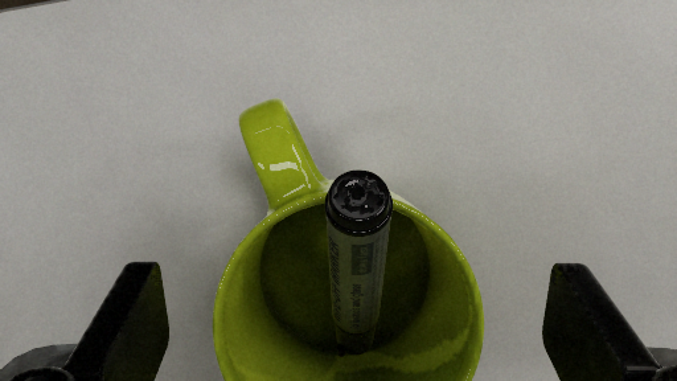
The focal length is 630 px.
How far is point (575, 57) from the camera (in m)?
0.281
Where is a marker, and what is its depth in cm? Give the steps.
Position in the image: (352, 285)
Endpoints: (327, 251), (387, 251)
Size in the image = 387 - 327 = 60 px
True size ≈ 1.8 cm
Depth = focal length × true size / size in the image = 630 × 1.8 / 60 = 18.9 cm
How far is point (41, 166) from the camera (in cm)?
28.6
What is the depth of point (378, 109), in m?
0.283
